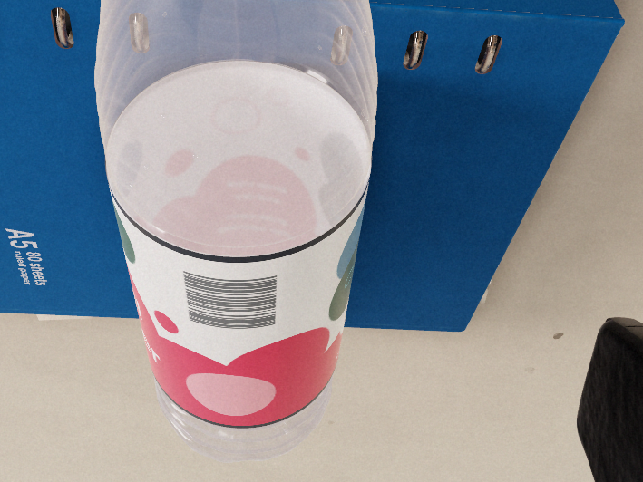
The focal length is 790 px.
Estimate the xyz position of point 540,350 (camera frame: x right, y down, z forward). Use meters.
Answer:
(0.096, 0.048, 0.355)

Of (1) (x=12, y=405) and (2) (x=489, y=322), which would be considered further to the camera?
(1) (x=12, y=405)

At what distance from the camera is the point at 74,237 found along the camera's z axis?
0.26 m

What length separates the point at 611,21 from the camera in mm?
198

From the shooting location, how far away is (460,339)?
34.7cm

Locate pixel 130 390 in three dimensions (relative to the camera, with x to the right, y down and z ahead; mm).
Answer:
(-91, 71, 373)

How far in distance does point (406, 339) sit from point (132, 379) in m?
0.13

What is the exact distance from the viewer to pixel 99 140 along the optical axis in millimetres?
225

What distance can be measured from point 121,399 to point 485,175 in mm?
223

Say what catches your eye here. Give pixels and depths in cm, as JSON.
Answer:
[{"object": "water bottle", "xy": [218, 81], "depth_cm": 13.4}]

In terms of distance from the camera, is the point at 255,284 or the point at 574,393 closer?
the point at 255,284

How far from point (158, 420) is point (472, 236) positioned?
20.8 centimetres

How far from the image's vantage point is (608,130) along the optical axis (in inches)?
10.06

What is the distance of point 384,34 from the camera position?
0.650ft

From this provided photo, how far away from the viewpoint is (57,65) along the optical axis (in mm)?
202

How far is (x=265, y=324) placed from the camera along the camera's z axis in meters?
0.19

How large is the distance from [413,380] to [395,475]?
0.349 feet
